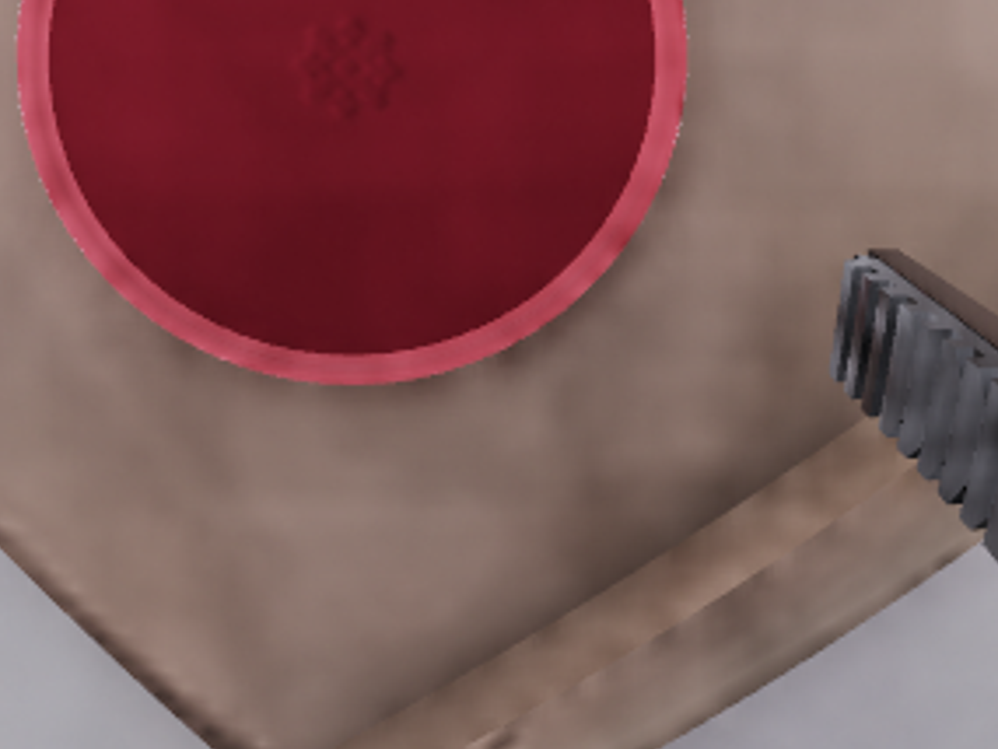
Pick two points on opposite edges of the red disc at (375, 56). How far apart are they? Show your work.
Real span ≈ 9.1 cm
Opposite edges: (18, 56), (685, 56)
Apparent span = 685 − 18 = 667 px
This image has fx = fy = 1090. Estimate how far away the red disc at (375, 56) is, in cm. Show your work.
Depth = focal length × real span / apparent span = 1090 × 9.1 / 667 = 14.9 cm
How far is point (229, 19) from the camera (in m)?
0.14
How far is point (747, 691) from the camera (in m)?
0.17
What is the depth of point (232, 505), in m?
0.17
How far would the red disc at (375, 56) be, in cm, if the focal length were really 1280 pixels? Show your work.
Depth = focal length × real span / apparent span = 1280 × 9.1 / 667 = 17.5 cm
